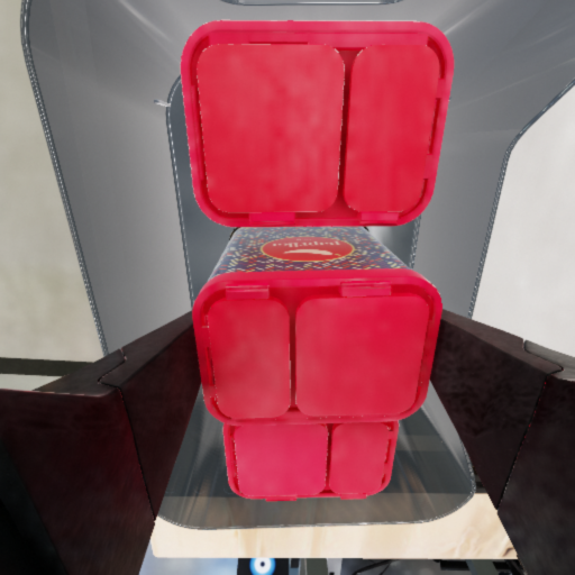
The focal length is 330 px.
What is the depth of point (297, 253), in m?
0.111
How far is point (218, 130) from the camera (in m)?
0.082
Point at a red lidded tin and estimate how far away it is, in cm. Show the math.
Position in the image: (361, 345)
Opposite edges: (193, 326), (439, 326)
Apparent size = 439 - 193 = 246 px
Physical size ≈ 6.6 cm
Depth = focal length * physical size / apparent size = 330 * 6.6 / 246 = 8.9 cm
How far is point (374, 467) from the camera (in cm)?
12.9
